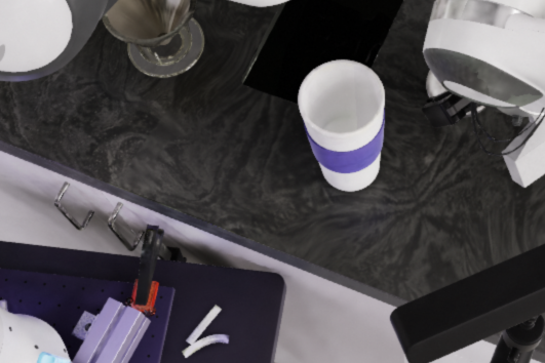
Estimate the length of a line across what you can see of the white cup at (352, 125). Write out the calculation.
Physical size ≈ 8.4 cm
Endpoints: (303, 125), (383, 125)
Size in the image = 383 - 303 = 80 px
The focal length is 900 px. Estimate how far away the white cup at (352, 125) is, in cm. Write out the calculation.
Depth = focal length * physical size / size in the image = 900 * 8.4 / 80 = 94.5 cm
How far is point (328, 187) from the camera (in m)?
1.050
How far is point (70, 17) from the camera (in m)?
0.540
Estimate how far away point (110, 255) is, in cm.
116.4
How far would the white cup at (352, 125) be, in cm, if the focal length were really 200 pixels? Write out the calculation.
Depth = focal length * physical size / size in the image = 200 * 8.4 / 80 = 21.0 cm
